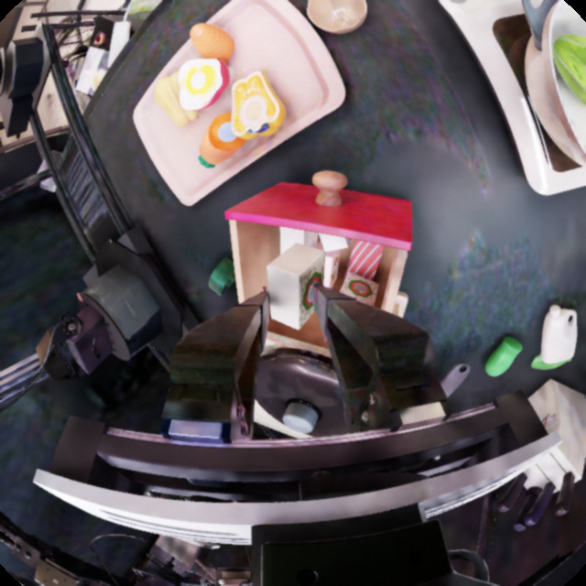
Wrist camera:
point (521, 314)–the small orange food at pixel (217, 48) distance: 15 inches
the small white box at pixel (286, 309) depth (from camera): 6 inches
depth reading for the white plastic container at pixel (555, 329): 7 inches
